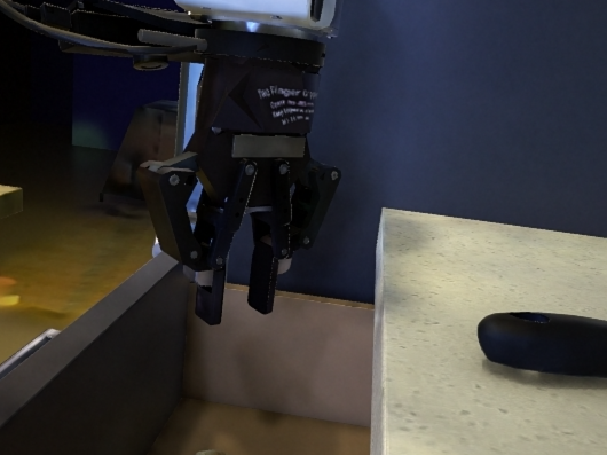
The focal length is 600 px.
In camera coordinates, the surface at (188, 293) has a depth of twenty-one inches.
Between the surface at (523, 291) and the surface at (518, 390), the one lying at greater depth is the surface at (523, 291).
The black spatula at (527, 335) sits nine inches from the camera.
Of the surface at (493, 334) and the surface at (242, 261), the one nearer the lens is the surface at (493, 334).
The camera sees the surface at (243, 167) at a depth of fourteen inches.
In camera coordinates, the surface at (88, 445) has a depth of fourteen inches.
The straight-line distance between the black spatula at (527, 335) and the surface at (523, 291) is five inches.
